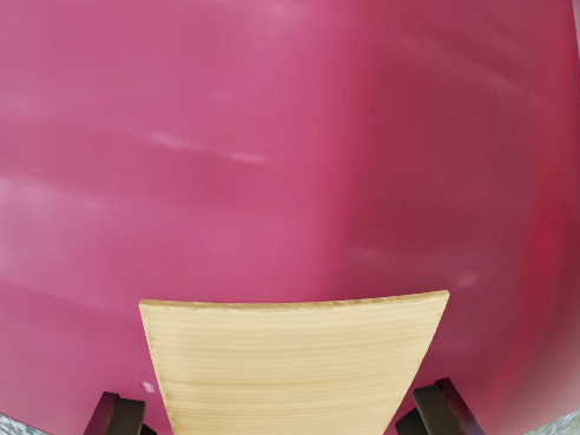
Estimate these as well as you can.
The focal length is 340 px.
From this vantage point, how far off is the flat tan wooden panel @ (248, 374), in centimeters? About 7.1 cm.
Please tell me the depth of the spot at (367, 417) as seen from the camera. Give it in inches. The depth is 3.4 in.
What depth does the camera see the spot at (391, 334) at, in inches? It's 2.8 in away.
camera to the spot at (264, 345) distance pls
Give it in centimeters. Looks like 6.7 cm.
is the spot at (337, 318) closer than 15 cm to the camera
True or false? True
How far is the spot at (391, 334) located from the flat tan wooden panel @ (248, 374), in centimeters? About 3.3 cm, straight-line.
